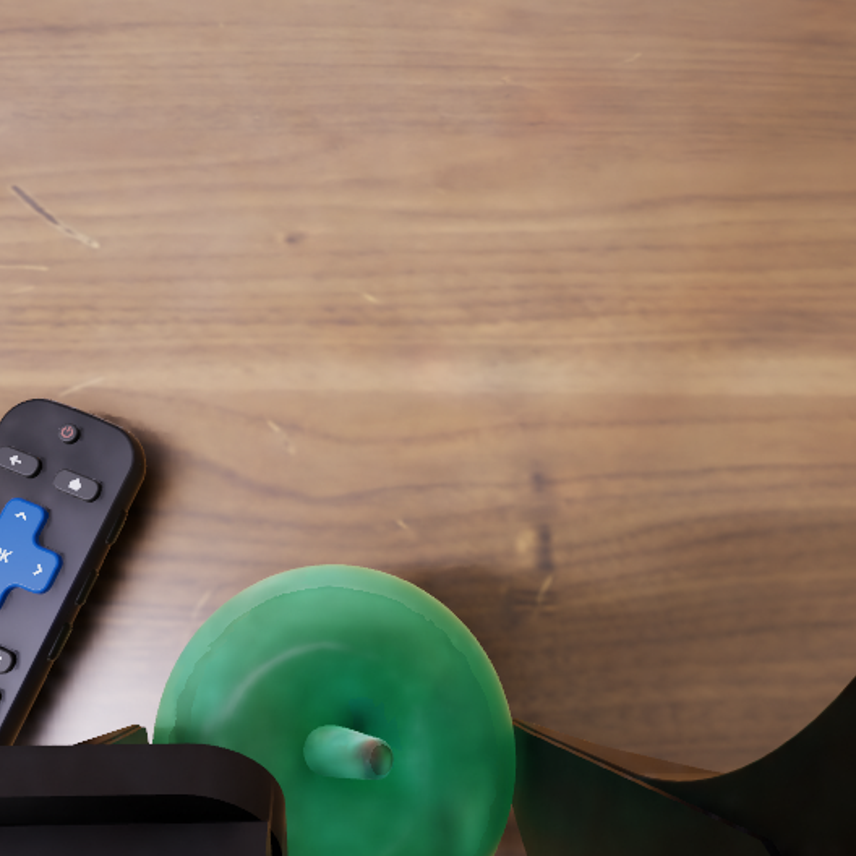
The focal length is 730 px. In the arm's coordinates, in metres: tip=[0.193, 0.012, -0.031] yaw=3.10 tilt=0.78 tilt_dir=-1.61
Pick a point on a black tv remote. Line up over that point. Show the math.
Black tv remote: pixel (4, 607)
Spot straight below the gripper: (328, 725)
Gap right in the image ≈ -0.080 m
Gap up in the image ≈ 0.029 m
Image right, in the arm's axes = (cos(yaw), sin(yaw)) = (cos(3.10), sin(3.10)) = (-0.999, 0.042)
Image up, in the arm's axes = (-sin(yaw), cos(yaw)) = (-0.042, -0.999)
Move = gap right * image right + gap up * image up = -0.080 * (-0.999, 0.042) + 0.029 * (-0.042, -0.999) = (0.079, -0.032) m
New position = tip + move = (0.193, 0.012) + (0.079, -0.032) = (0.272, -0.020) m
Distance to move = sqrt(0.079^2 + (-0.032)^2) = 0.085 m
Already lined up (within 0.02 m)? 0.085 >= 0.02, so no
